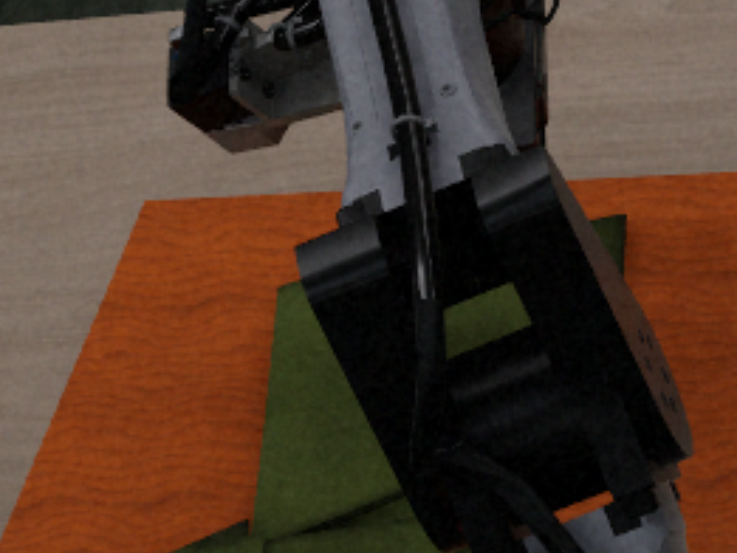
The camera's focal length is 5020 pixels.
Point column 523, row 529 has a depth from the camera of 1.71 m.
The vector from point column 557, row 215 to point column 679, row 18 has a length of 0.65 m.
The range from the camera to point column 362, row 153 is 1.69 m.
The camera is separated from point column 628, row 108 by 2.26 m.
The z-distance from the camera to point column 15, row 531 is 2.10 m.
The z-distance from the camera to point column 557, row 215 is 1.64 m.
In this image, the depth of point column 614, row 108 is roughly 2.26 m.
